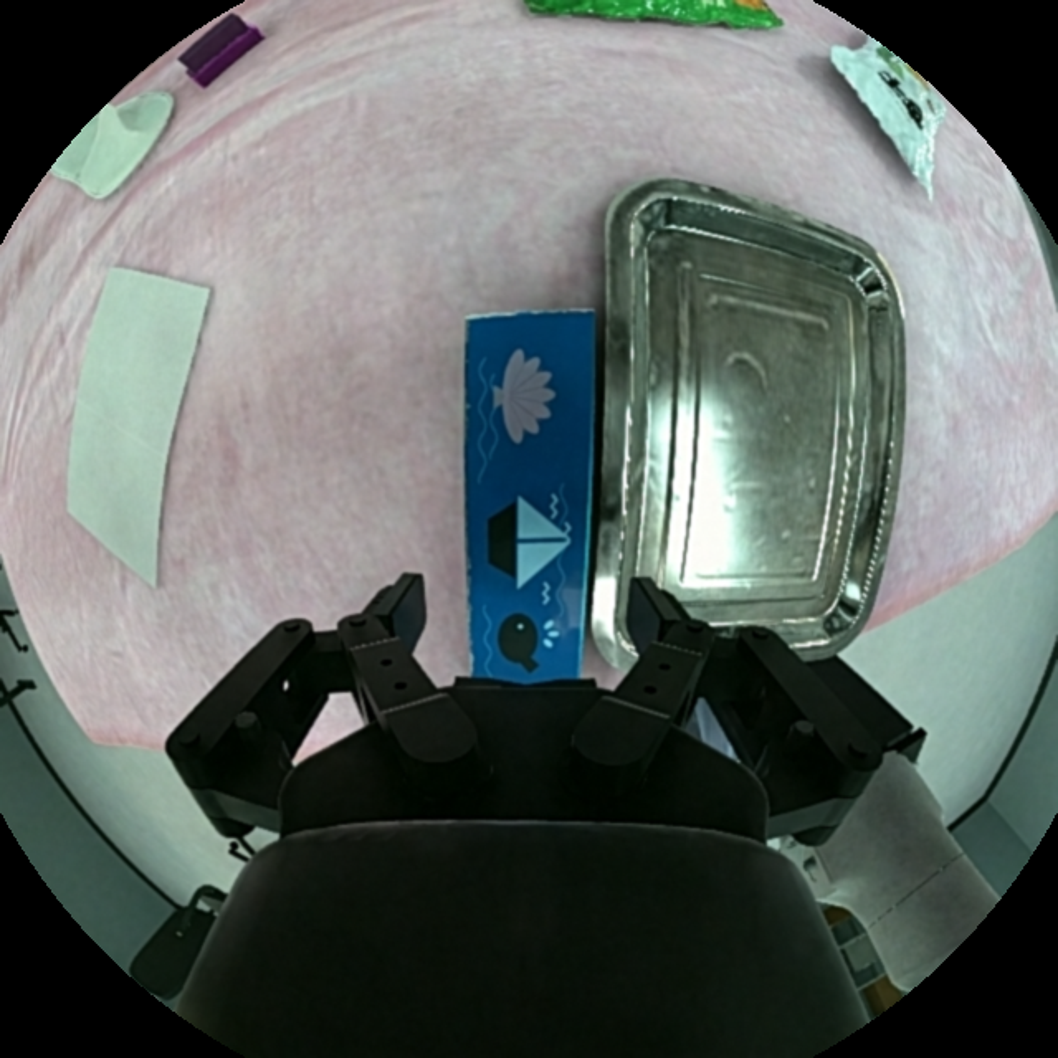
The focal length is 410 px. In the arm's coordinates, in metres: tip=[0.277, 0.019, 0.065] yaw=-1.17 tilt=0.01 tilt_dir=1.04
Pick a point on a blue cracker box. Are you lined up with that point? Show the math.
Blue cracker box: at (508, 610)
Spot straight below the gripper: (526, 590)
Gap right in the picture ≈ -0.006 m
Gap up in the picture ≈ -0.009 m
Picture right, in the arm's axes = (cos(yaw), sin(yaw)) = (cos(-1.17), sin(-1.17)) = (0.390, -0.921)
Picture up, in the arm's axes = (-sin(yaw), cos(yaw)) = (0.921, 0.390)
Move = gap right × picture right + gap up × picture up = -0.006 × (0.390, -0.921) + (-0.009) × (0.921, 0.390) = (-0.011, 0.002) m
Target = tip + move = (0.277, 0.019) + (-0.011, 0.002) = (0.266, 0.021) m
Distance to move = √((-0.011)² + 0.002²) = 0.011 m
Lined up (within 0.02 m)? 0.011 < 0.02, so yes
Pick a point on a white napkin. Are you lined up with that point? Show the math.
White napkin: at (118, 366)
Spot straight below the gripper: (526, 590)
Gap right in the picture ≈ -0.295 m
Gap up in the picture ≈ 0.125 m
Picture right, in the arm's axes = (cos(yaw), sin(yaw)) = (cos(-1.17), sin(-1.17)) = (0.390, -0.921)
Picture up, in the arm's axes = (-sin(yaw), cos(yaw)) = (0.921, 0.390)
Move = gap right × picture right + gap up × picture up = -0.295 × (0.390, -0.921) + 0.125 × (0.921, 0.390) = (0.000, 0.320) m
Target = tip + move = (0.277, 0.019) + (0.000, 0.320) = (0.277, 0.339) m
Distance to move = √(0.000² + 0.320²) = 0.320 m
Lined up (within 0.02 m)? 0.320 ≥ 0.02, so no
